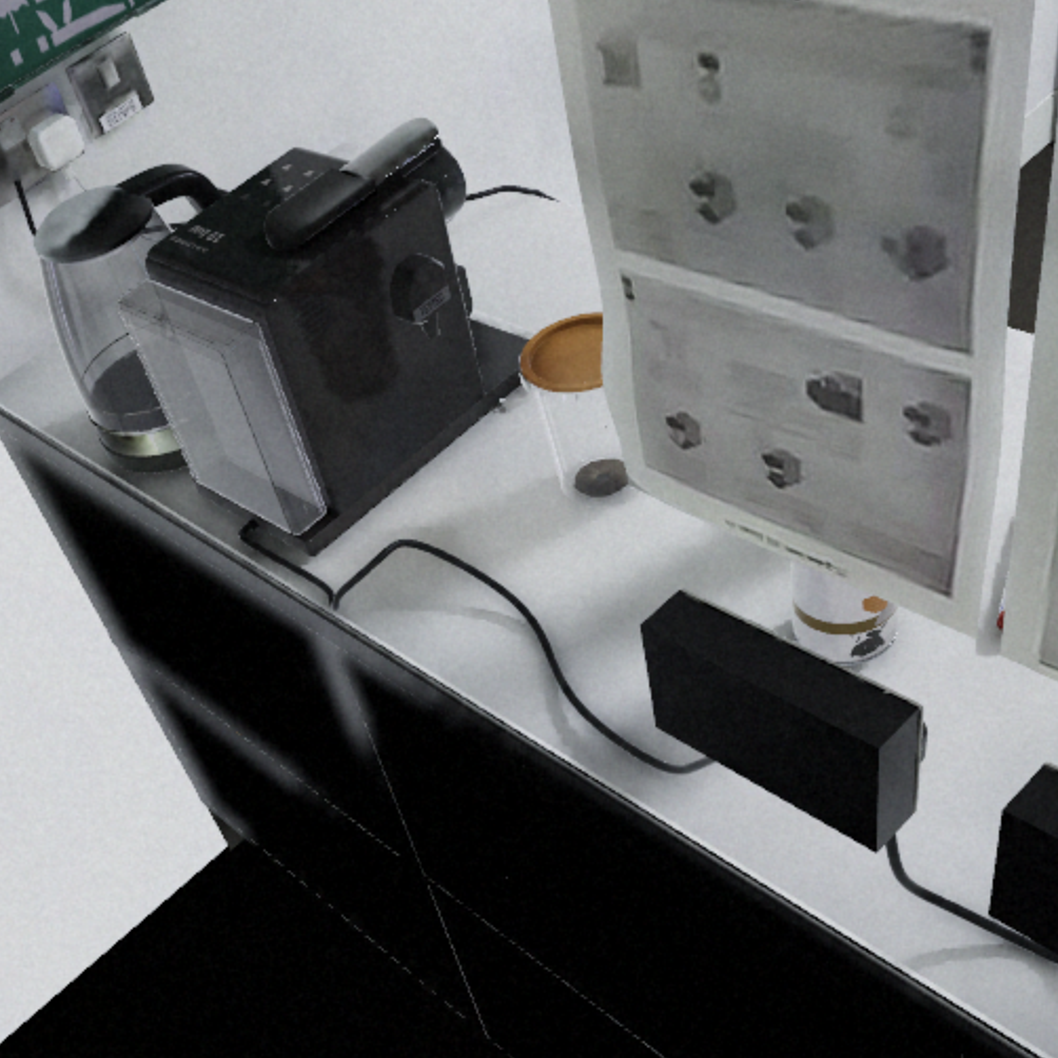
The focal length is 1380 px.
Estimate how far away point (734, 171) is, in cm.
52.8
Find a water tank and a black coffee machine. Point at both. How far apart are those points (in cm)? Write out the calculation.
Water tank: at (186, 346), depth ≈ 111.8 cm
Black coffee machine: at (355, 363), depth ≈ 115.7 cm
Difference in the image plane ≈ 13.7 cm
Depth difference = 115.7 − 111.8 = 3.9 cm
Distance = √(difference in the image plane² + depth difference²) = √(13.7² + 3.9²) = 14.2 cm
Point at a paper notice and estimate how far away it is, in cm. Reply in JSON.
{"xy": [814, 138], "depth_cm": 49.0}
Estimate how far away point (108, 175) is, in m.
1.561
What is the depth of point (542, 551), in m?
1.157
